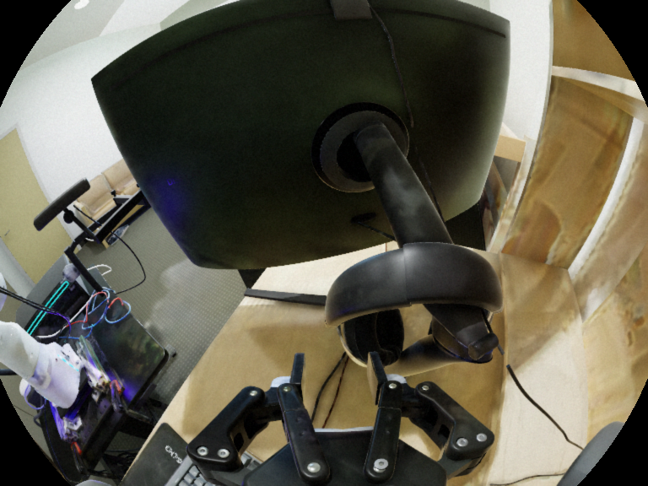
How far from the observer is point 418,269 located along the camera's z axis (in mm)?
154

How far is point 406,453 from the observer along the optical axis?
0.071 m

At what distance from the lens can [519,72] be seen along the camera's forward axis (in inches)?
32.96

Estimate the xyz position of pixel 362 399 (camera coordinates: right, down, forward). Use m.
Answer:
(0.064, 0.263, 0.344)

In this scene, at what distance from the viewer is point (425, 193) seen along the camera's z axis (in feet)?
0.656

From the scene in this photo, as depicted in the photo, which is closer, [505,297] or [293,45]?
[293,45]

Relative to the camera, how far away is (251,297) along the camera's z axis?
21.18 inches

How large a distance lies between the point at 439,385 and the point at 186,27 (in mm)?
636

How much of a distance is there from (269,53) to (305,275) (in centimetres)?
46.8

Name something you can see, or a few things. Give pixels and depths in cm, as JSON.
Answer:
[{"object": "headphones", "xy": [379, 299], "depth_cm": 16.2}, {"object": "black cable", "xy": [531, 401], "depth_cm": 12.4}]

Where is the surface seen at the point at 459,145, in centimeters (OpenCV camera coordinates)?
(20.3, -14.6, 30.4)

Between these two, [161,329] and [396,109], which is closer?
[396,109]

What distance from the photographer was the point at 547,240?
428 mm

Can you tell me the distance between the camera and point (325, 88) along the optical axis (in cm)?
22.0

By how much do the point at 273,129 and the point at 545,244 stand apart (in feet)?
2.180

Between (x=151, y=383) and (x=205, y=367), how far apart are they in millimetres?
197

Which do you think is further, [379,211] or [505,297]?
[505,297]

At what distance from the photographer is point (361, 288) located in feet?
0.575
